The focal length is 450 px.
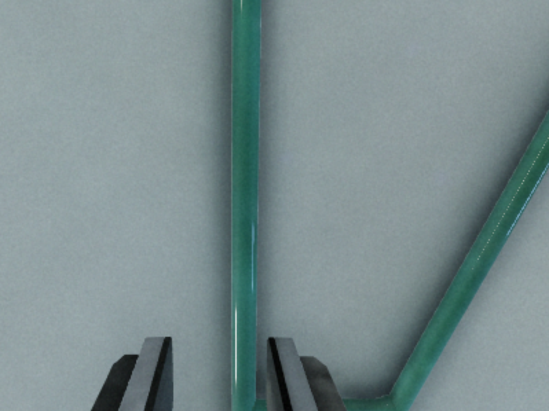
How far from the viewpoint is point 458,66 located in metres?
0.152

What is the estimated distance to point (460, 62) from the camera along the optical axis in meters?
0.151

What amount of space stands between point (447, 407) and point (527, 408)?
30mm

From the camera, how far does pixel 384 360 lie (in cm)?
16.6

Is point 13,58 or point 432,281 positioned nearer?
point 13,58

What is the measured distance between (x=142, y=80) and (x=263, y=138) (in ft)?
0.139

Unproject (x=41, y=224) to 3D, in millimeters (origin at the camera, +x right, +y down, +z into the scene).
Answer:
(-79, 6, 144)

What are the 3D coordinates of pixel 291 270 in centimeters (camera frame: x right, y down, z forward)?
(0.5, 2.3, 15.7)

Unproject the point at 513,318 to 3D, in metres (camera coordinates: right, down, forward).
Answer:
(0.085, 0.041, 0.169)

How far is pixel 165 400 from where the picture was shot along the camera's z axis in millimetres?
98

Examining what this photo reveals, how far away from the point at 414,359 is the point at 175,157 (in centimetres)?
10.8

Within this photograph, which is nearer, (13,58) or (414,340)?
(13,58)

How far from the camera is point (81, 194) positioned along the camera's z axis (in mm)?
144

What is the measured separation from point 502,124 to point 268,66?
0.078 m

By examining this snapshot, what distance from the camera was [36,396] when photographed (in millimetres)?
154

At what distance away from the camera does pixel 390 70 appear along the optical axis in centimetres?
14.9

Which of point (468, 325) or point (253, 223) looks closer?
point (253, 223)

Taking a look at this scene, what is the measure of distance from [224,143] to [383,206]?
57 mm

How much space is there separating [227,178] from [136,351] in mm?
71

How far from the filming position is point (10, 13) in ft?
0.437

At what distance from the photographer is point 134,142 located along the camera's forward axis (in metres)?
0.144
